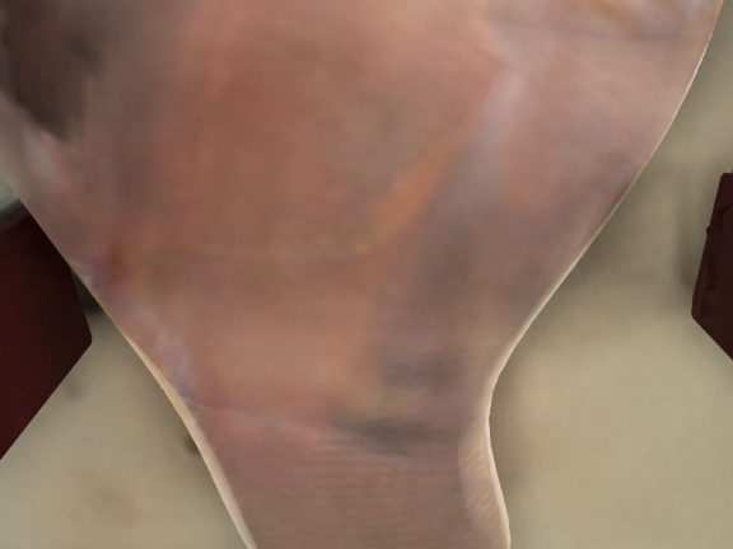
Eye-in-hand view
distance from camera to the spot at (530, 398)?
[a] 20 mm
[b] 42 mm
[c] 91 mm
c
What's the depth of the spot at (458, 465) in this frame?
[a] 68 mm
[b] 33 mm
a
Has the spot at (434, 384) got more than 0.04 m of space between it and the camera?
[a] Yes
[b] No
a
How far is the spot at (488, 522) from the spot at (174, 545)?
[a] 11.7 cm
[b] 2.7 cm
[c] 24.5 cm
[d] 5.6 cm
d
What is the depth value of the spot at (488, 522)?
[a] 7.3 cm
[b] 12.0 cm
a
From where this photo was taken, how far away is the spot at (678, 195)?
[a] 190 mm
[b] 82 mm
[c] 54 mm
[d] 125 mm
b
